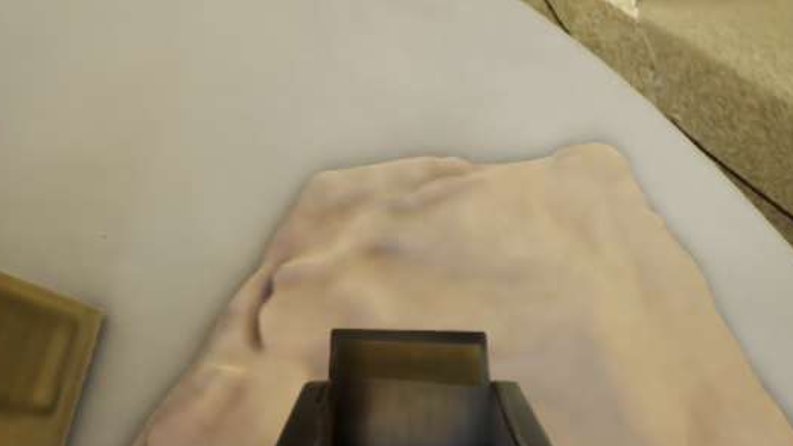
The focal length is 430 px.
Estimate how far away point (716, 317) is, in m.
0.193
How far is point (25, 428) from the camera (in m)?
0.159
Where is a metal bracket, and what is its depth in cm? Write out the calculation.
Pixel: (399, 387)
Edges: (334, 401), (488, 401)
Apparent span = 488 - 334 = 154 px
Real span ≈ 3.7 cm
Distance = focal length × real span / apparent span = 430 × 3.7 / 154 = 10.3 cm
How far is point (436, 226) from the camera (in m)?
0.212
